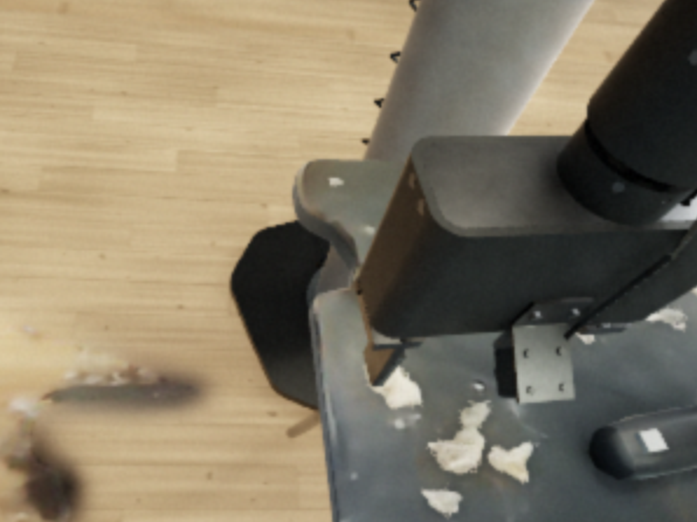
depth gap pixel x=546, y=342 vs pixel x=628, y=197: 5 centimetres
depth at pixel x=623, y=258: 22 centimetres
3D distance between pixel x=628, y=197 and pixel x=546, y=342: 8 centimetres
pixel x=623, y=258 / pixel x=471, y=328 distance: 6 centimetres
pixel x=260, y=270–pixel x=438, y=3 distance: 67 centimetres
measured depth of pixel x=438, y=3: 67 centimetres
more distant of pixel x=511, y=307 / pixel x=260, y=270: pixel x=260, y=270
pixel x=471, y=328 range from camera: 24 centimetres
